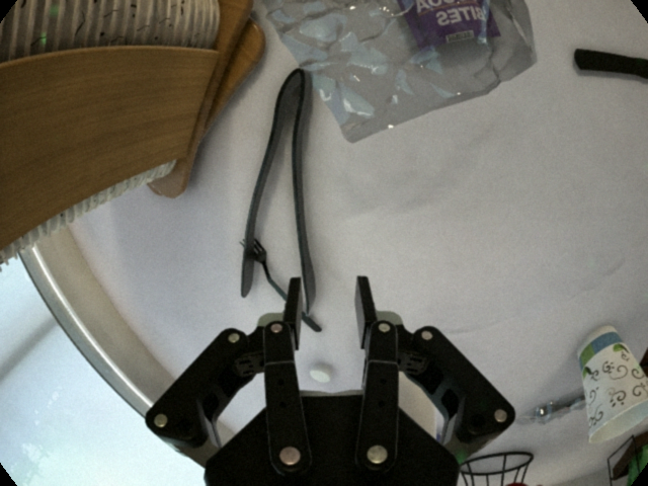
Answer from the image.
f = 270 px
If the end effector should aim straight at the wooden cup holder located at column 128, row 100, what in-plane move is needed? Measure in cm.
left: 11.9cm, then up: 11.7cm
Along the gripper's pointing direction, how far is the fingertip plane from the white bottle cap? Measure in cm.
roughly 7.3cm
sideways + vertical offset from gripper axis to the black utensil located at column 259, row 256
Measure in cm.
left: 6.8cm, then down: 4.4cm
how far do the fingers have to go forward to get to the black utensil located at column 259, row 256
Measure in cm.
roughly 10.4cm
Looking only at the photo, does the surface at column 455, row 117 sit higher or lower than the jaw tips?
higher
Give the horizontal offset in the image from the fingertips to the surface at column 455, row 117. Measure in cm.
right: 8.6cm
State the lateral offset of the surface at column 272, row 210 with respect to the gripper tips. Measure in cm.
left: 4.9cm
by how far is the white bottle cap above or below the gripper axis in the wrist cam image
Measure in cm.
down: 20.4cm
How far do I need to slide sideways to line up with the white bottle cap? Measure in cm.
left: 0.5cm
